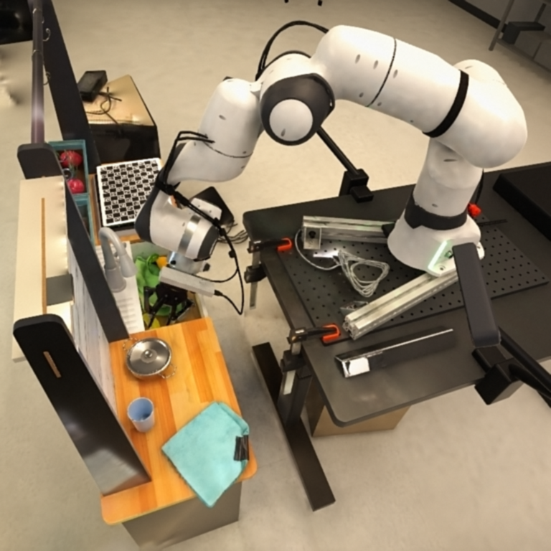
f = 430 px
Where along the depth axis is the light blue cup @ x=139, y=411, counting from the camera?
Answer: 87.7 cm
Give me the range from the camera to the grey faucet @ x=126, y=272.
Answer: 96.5 cm
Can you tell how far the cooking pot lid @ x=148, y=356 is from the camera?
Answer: 94.1 cm
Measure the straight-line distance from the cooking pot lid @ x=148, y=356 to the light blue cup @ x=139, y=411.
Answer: 11.8 cm
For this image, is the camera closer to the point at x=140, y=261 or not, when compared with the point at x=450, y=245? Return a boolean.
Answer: false
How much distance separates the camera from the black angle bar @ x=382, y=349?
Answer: 84.9 cm
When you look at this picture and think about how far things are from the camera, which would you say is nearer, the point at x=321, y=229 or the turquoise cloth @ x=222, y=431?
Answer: the turquoise cloth @ x=222, y=431
